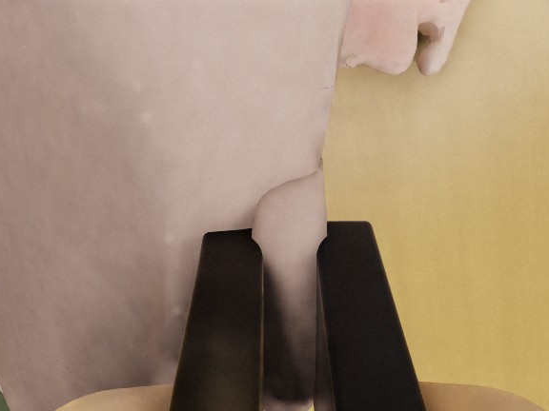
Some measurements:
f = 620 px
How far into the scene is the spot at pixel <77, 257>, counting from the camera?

8.9cm

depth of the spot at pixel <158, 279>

7.6cm

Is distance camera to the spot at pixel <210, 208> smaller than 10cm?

yes

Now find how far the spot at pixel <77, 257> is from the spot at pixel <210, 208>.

2.8cm

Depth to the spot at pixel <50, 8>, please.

7.6cm

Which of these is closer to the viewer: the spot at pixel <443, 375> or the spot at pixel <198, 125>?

the spot at pixel <198, 125>

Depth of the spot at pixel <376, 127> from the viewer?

26.3cm

